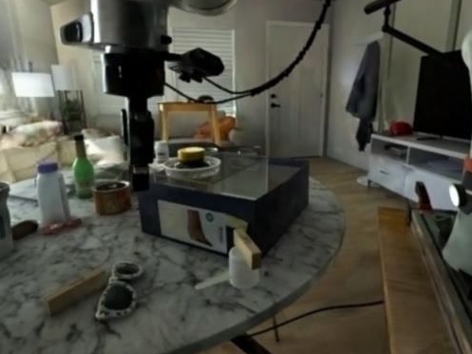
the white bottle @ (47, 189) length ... 113 mm.
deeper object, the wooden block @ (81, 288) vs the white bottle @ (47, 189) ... The white bottle.
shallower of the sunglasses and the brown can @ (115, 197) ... The sunglasses.
